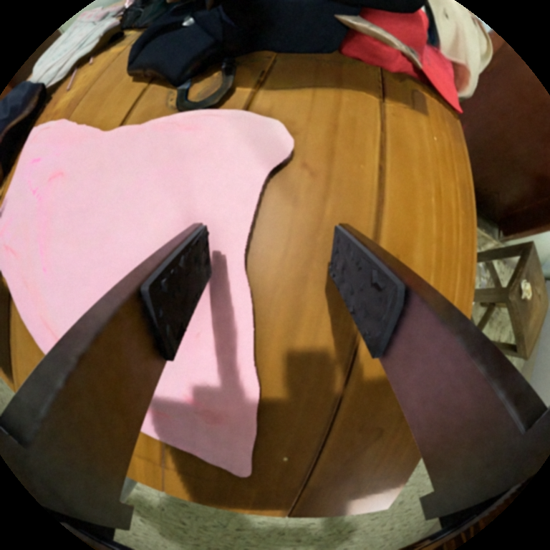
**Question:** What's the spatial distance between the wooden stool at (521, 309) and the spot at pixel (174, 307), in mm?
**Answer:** 996 millimetres

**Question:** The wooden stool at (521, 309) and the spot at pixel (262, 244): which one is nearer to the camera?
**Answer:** The spot at pixel (262, 244)

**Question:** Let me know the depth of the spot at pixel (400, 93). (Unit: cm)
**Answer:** 13.4 centimetres

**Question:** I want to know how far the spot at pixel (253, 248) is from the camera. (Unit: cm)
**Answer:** 11.9 centimetres

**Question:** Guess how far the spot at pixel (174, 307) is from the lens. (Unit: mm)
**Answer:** 54 millimetres

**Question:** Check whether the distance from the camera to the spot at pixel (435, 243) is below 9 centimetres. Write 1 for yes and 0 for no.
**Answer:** 0

